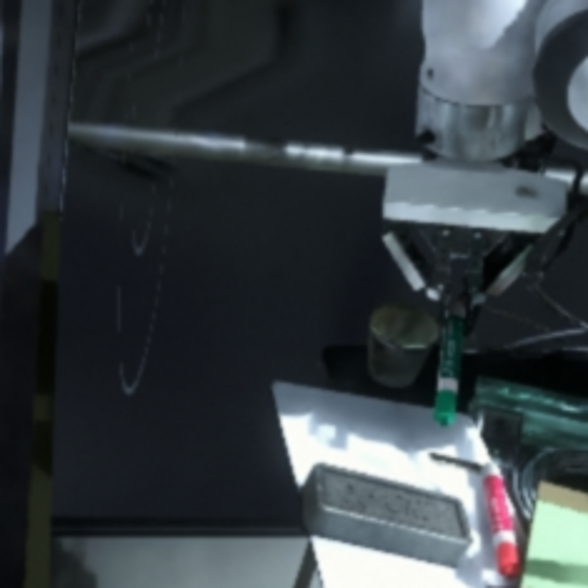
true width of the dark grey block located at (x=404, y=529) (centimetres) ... 5.5
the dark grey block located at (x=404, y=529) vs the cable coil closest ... dark grey block
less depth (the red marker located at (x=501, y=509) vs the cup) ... red marker
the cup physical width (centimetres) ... 6.2
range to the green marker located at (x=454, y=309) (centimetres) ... 98.6
